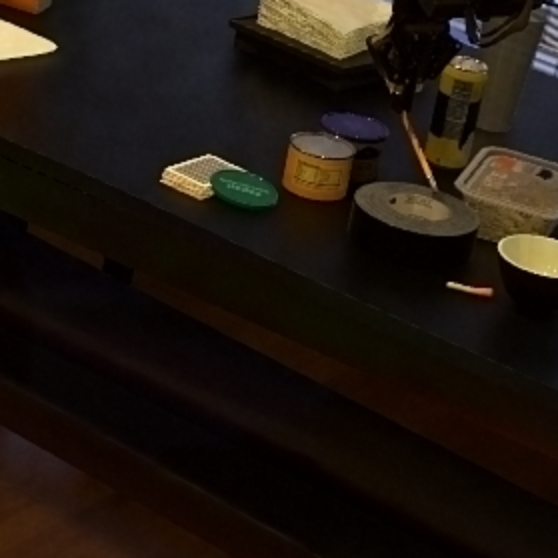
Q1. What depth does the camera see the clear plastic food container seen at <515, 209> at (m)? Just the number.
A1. 2.71

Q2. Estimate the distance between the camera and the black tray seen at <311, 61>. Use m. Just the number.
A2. 3.17

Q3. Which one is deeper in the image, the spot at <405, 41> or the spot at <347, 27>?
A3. spot at <347, 27>

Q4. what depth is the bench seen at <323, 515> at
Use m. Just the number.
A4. 2.66

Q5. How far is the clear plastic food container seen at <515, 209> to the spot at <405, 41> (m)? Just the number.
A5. 0.25

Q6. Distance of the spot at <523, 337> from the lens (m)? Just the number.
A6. 2.53

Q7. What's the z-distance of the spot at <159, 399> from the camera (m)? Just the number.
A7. 2.85

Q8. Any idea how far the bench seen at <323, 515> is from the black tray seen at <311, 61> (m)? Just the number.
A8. 0.78

